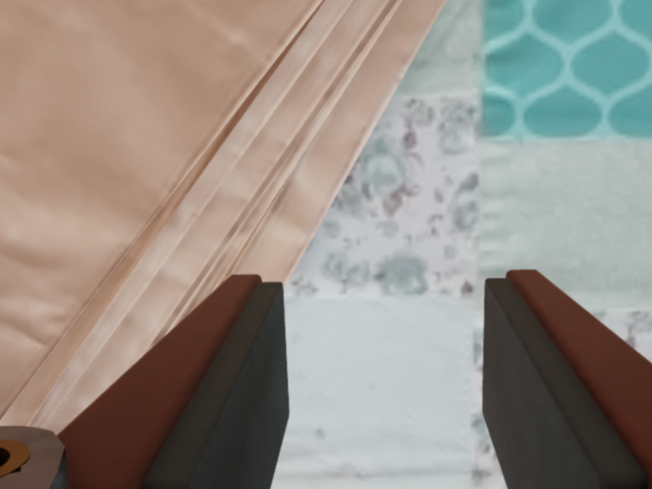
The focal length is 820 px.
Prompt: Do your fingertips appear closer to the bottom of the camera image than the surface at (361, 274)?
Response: yes

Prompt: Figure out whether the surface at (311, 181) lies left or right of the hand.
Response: left

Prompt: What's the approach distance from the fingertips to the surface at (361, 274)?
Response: 19.2 cm

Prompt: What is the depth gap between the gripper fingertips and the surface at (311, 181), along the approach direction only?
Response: 17.9 cm

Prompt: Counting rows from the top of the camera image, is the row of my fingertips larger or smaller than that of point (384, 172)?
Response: larger

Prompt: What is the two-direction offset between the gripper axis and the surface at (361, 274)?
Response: left by 0.6 cm, then down by 3.2 cm

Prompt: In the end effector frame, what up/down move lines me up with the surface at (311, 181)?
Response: up by 0.3 cm

